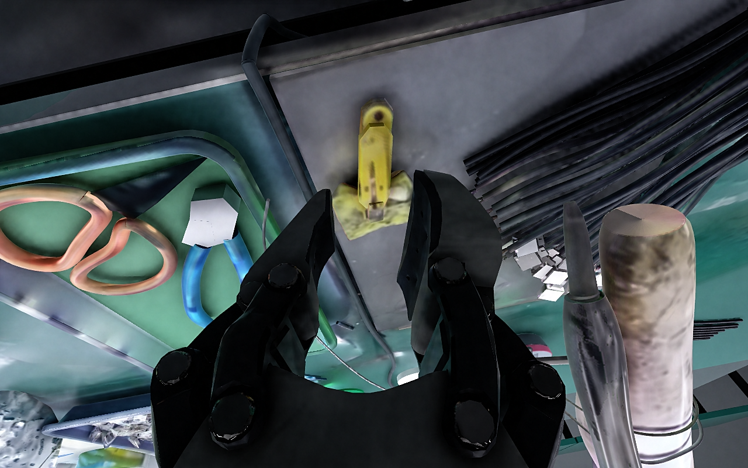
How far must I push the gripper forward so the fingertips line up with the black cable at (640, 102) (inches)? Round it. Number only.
2

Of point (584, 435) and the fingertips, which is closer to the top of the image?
The fingertips

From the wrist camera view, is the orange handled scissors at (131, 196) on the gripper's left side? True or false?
True

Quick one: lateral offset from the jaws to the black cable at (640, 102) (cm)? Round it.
12 to the right

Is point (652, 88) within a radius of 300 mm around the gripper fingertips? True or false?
True

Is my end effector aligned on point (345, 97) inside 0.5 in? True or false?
False

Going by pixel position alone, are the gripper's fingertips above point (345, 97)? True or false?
False

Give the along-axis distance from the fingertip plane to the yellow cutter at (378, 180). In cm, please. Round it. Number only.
2

